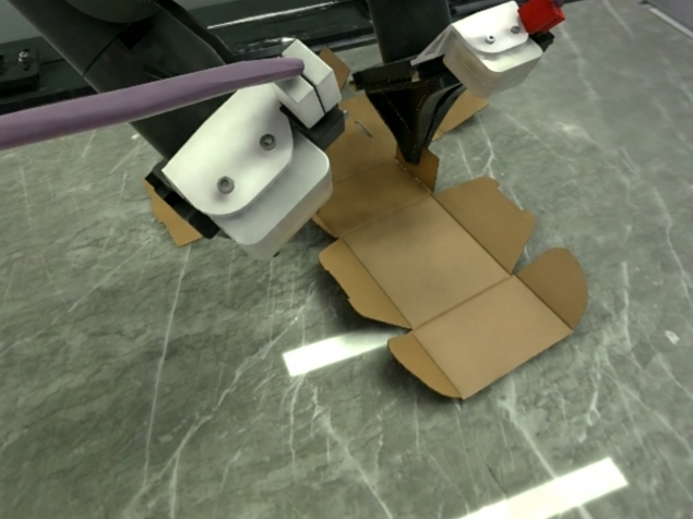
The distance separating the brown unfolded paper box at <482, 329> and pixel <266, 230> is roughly 28 centimetres.
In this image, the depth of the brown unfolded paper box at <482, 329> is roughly 41 centimetres.
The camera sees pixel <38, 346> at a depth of 36 centimetres.
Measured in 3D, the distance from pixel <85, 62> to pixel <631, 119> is 56 centimetres.
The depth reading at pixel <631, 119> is 58 centimetres.
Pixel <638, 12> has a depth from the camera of 71 centimetres.
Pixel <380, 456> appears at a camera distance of 35 centimetres.
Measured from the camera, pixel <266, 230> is 16 centimetres away.
